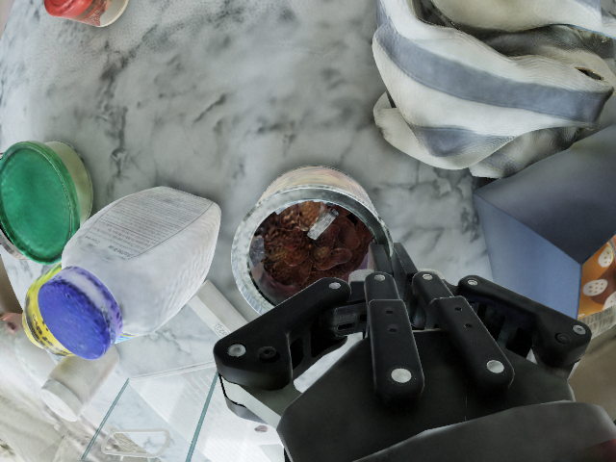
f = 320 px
Does the white bottle at (153, 246) lie beyond 7.1 cm of the camera? Return a boolean.
Answer:
true
Is the open container at (311, 190) or pixel (255, 191) the nearer one?
Answer:
open container at (311, 190)
At what distance from the camera does pixel (495, 57) appear, in cm? A rough figure will do.
Answer:
10
